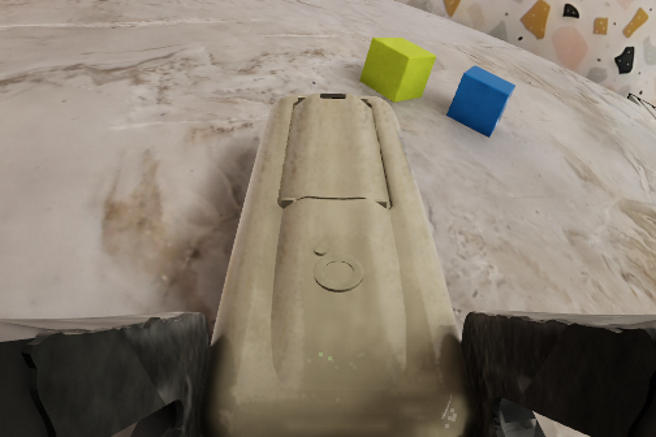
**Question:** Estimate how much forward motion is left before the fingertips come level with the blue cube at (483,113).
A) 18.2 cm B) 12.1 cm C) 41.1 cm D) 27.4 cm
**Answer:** A)

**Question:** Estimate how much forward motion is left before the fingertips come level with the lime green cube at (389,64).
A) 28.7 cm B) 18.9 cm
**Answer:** B)

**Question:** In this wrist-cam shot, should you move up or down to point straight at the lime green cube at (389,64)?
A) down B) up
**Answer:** B)

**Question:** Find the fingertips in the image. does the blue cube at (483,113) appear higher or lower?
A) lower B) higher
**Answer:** B)

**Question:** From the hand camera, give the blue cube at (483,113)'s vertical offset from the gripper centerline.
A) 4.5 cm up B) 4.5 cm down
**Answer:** A)

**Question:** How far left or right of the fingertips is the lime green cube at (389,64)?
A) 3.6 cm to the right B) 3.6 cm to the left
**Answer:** A)

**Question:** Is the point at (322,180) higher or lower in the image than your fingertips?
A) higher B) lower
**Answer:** A)

